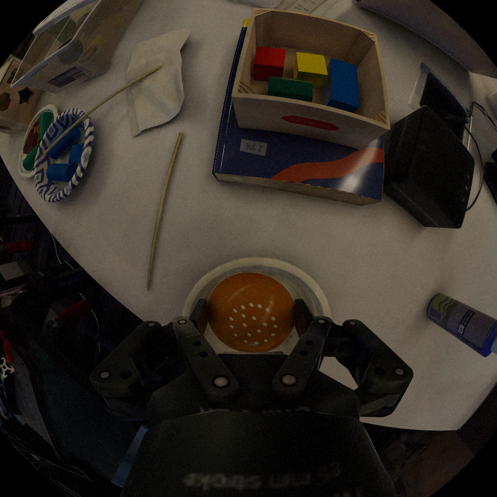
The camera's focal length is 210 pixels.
the white napkin located at (155, 94) left-right relation to gripper - left
the blue textbook located at (328, 166) separation from fingertips - 6.1 inches
the white napkin located at (155, 94) distance from viewpoint - 8.4 inches
the red block located at (266, 59) lateral side relative to the gripper - right
